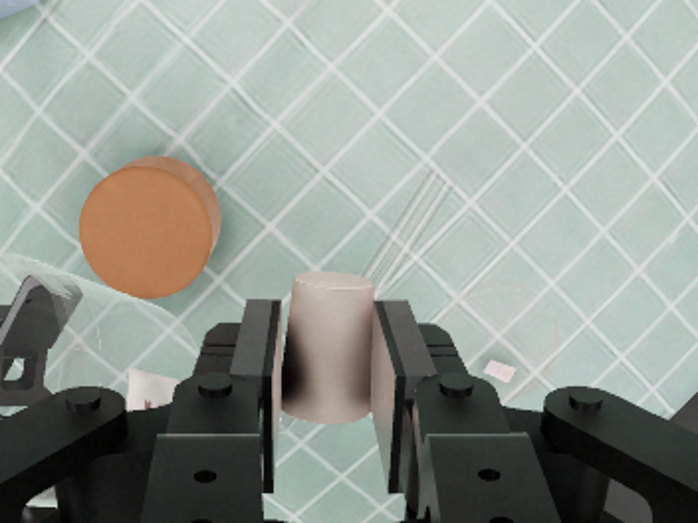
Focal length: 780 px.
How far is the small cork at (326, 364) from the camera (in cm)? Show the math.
True size ≈ 3.0 cm
Edges: (324, 423), (330, 271)
Size in pixels = sqrt((330 - 324)^2 + (423 - 271)^2) = 152 px
Depth = focal length * true size / size in pixels = 780 * 3.0 / 152 = 15.4 cm
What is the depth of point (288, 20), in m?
0.449
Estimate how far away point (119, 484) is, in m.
0.100
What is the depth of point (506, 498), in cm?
7.3
